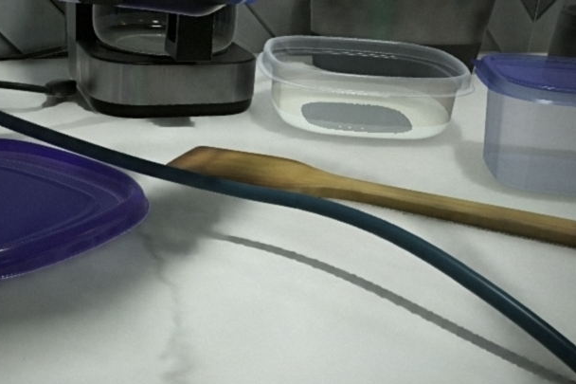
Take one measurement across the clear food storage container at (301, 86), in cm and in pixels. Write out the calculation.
Real size ≈ 14.3 cm
Opposite edges: (271, 81), (462, 95)
Apparent size = √((462 − 271)² + (95 − 81)²) = 192 px
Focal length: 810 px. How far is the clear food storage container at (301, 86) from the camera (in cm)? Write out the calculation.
Depth = focal length × real size ÷ apparent size = 810 × 14.3 ÷ 192 = 60.3 cm
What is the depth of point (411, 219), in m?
0.477
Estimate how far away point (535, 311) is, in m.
0.378
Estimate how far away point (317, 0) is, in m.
0.838
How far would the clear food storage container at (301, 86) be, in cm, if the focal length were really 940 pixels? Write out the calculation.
Depth = focal length × real size ÷ apparent size = 940 × 14.3 ÷ 192 = 70.0 cm
